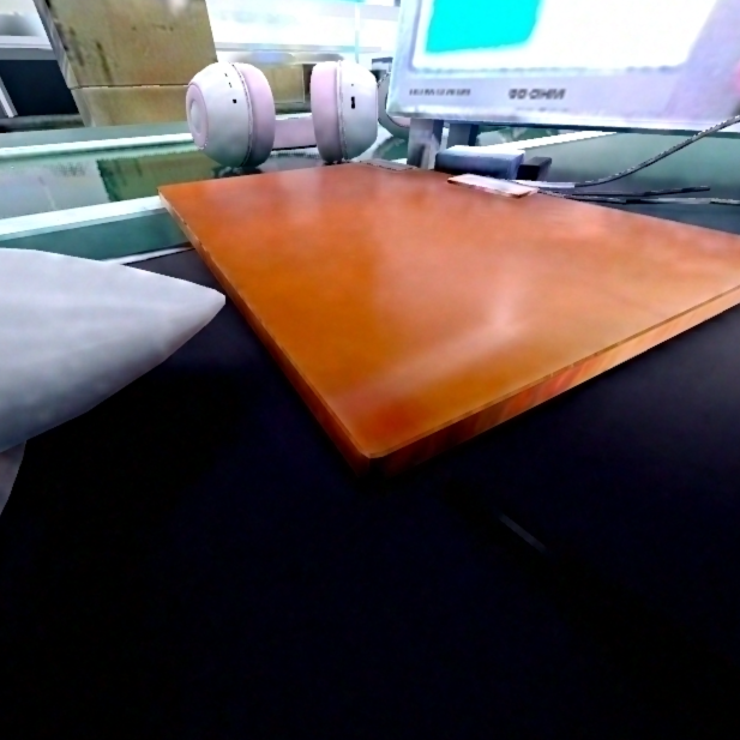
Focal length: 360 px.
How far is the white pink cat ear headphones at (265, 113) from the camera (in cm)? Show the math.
True size ≈ 18.2 cm
Endpoints: (187, 114), (377, 113)
Apparent size = √((377 − 187)² + (114 − 113)²) = 190 px
Distance = focal length × true size ÷ apparent size = 360 × 18.2 ÷ 190 = 34.5 cm
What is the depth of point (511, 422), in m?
0.078
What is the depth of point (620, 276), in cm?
11.4
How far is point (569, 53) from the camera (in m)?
0.212
